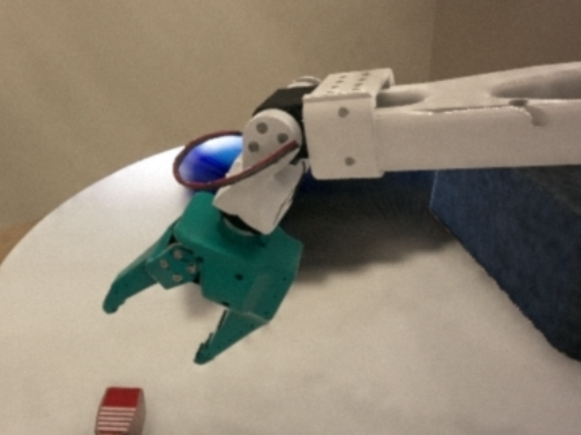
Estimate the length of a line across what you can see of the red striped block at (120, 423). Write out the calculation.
True size ≈ 2.9 cm
Edge pixels: (97, 413), (141, 433)
Apparent size = sqrt((141 - 97)^2 + (433 - 413)^2) = 48 px
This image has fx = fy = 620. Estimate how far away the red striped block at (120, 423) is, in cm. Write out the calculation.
Distance = focal length * true size / apparent size = 620 * 2.9 / 48 = 37.5 cm
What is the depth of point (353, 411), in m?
0.38
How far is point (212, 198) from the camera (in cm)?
33.6
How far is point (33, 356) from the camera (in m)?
0.45
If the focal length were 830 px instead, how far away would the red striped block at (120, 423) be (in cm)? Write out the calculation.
Distance = focal length * true size / apparent size = 830 * 2.9 / 48 = 50.1 cm
